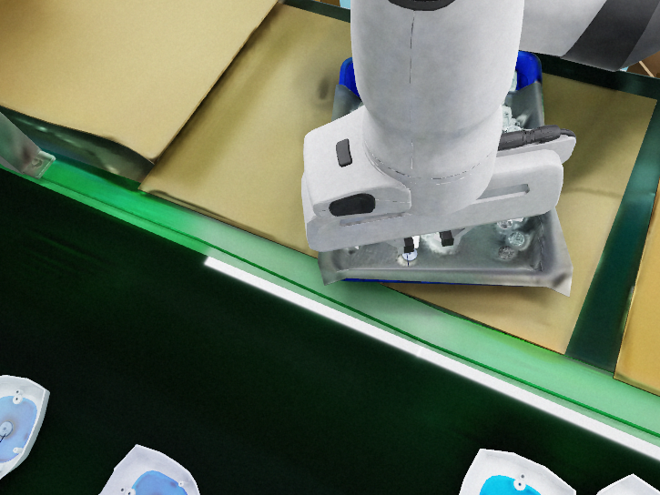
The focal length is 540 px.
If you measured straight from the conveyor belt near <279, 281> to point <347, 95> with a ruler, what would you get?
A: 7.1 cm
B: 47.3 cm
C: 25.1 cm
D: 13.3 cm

C

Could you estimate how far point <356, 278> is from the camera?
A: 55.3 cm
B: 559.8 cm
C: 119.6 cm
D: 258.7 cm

A

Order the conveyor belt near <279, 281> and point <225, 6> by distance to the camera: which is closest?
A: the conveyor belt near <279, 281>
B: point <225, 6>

A

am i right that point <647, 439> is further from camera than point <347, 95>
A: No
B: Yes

A

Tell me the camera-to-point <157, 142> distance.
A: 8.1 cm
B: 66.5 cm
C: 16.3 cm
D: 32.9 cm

B

